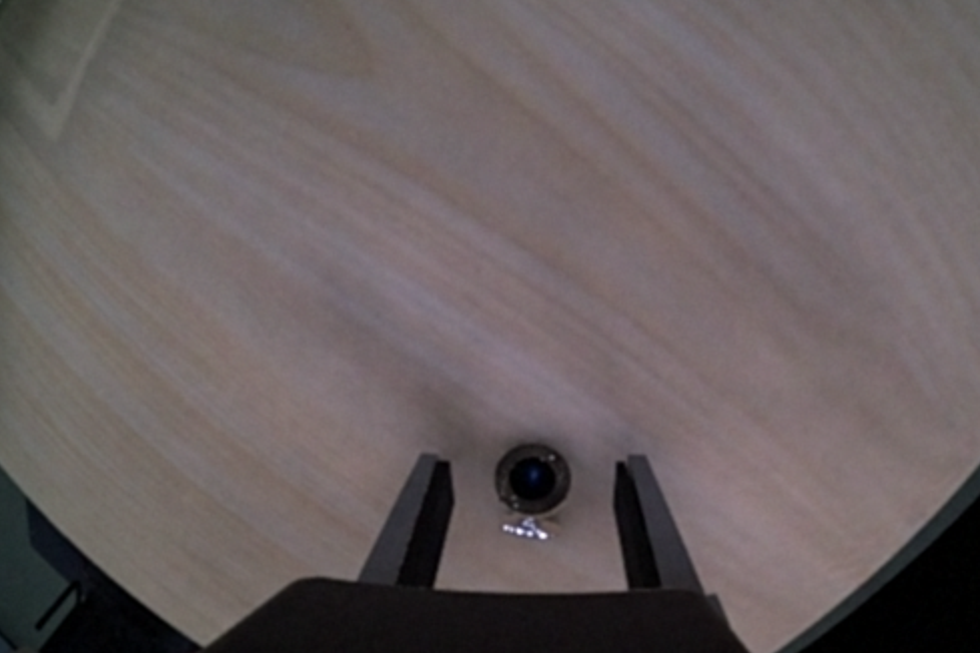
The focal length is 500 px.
Say whether the arm needs to shift left or right to align with the spot at pixel (618, 445). Answer in JSON.
=> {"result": "right"}
What's the distance from the claw tips to the spot at pixel (662, 121) in m? Answer in JSON.
=> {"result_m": 0.083}
Work out whether, in its camera frame, the gripper shifts up or down to point straight at the spot at pixel (467, 491). Answer in JSON.
=> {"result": "down"}
